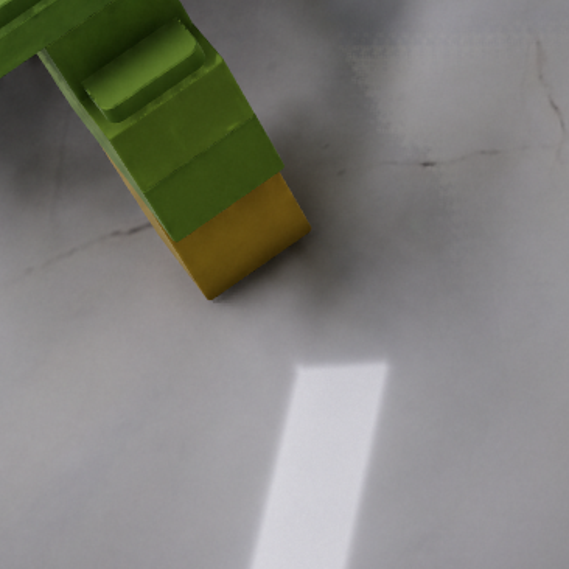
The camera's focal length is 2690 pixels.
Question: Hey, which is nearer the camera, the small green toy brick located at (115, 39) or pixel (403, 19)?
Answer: small green toy brick located at (115, 39)

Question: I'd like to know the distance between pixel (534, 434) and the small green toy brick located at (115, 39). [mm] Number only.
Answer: 130

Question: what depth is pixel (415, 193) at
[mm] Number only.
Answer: 665

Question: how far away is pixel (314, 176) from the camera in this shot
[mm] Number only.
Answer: 682

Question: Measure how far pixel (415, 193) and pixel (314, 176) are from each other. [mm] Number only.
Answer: 30

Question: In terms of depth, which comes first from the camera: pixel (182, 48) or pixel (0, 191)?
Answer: pixel (182, 48)

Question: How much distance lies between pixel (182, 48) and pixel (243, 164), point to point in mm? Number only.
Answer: 35

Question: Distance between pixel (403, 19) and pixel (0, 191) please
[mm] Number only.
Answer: 118

